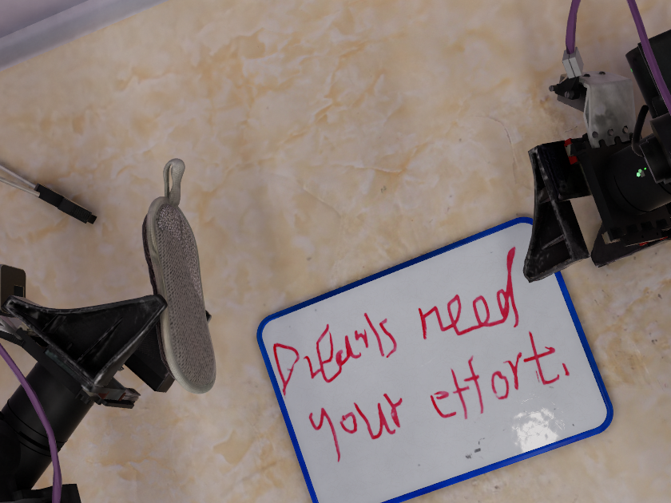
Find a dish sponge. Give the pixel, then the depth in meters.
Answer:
[160, 252], 0.978 meters

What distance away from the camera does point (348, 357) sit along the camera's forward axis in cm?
124.1

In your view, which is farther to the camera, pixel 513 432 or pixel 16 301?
pixel 513 432

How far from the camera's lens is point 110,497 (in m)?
1.303

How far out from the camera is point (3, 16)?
52.05 inches

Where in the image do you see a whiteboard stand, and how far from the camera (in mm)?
(47, 192), 1309 mm

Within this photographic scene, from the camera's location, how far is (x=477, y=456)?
120.2 cm

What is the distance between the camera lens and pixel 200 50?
4.298ft

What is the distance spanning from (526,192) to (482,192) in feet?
0.140

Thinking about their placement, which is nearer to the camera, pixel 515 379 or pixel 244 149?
pixel 515 379

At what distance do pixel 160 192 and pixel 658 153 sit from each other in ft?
1.833

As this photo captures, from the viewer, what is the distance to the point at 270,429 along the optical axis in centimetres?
126.2

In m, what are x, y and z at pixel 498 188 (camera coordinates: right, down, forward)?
(0.155, -0.061, 1.218)

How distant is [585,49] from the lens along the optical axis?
1205mm

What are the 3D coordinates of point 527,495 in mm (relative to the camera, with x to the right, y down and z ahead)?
(179, 228, 1191)

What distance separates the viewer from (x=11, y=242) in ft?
4.439

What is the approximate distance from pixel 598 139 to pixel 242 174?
1.244ft

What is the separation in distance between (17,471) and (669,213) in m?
0.584
